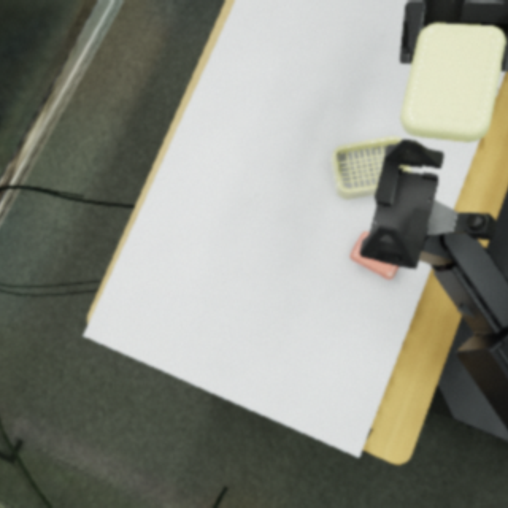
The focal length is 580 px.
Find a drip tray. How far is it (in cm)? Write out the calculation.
Location: (442, 83)
Edge pixels: (441, 139), (464, 23)
Size in the image = sqrt((464 - 441)^2 + (139 - 23)^2) = 118 px
Actual size ≈ 12.0 cm
Depth = focal length * actual size / size in the image = 580 * 12.0 / 118 = 59.0 cm
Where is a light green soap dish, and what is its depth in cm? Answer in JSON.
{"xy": [369, 143], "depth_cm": 97.4}
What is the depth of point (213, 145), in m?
1.045
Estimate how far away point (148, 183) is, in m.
1.068
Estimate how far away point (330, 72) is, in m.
1.042
